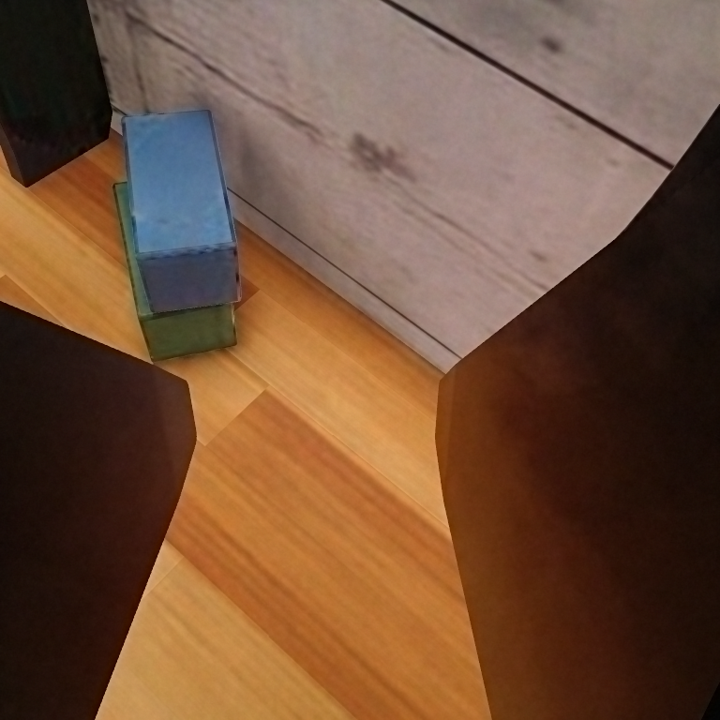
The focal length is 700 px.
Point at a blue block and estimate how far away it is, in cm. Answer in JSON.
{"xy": [169, 239], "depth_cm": 20.1}
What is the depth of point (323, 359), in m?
0.25
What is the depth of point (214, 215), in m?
0.21
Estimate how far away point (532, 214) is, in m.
0.18
